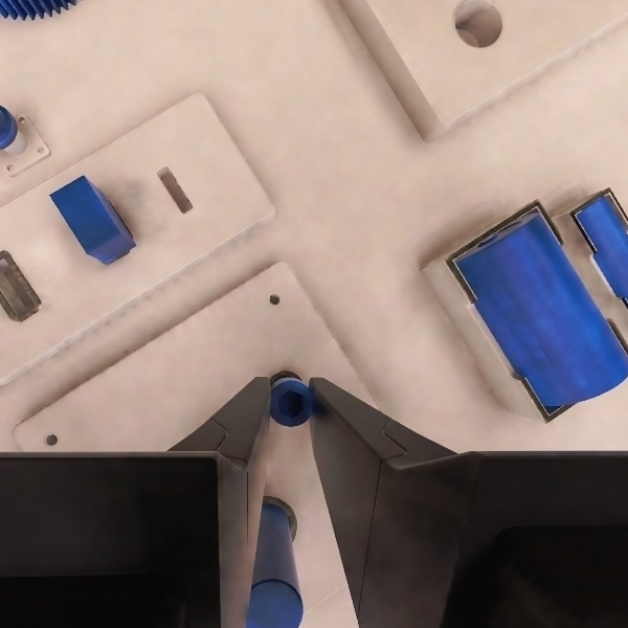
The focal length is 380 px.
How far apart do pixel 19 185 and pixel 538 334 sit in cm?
18.4

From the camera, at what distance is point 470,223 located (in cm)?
15.6

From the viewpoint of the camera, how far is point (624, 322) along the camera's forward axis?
0.154 metres

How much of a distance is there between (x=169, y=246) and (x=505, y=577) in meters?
0.124

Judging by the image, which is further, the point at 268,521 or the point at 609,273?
the point at 609,273

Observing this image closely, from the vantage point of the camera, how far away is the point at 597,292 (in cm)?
15.7

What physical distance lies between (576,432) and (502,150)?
115 mm

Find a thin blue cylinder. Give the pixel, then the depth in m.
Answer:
[608,241], 0.148 m

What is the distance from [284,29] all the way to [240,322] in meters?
0.113

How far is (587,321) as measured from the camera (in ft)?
0.408

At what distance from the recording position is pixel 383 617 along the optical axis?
0.060 m

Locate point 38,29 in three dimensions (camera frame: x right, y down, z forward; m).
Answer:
(-0.101, -0.103, 0.134)

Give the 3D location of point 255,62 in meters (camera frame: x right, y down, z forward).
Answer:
(-0.023, -0.094, 0.146)

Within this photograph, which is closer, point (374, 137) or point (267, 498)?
point (267, 498)

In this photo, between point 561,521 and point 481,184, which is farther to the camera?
point 481,184

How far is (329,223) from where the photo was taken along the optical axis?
147 mm

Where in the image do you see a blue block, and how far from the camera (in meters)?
(76,201), 0.109 meters

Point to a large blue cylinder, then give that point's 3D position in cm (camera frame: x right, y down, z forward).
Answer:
[534, 306], at (6.7, -0.2, 12.4)

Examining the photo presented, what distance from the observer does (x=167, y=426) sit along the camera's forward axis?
0.409 ft

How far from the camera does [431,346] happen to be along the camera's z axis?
0.493 feet
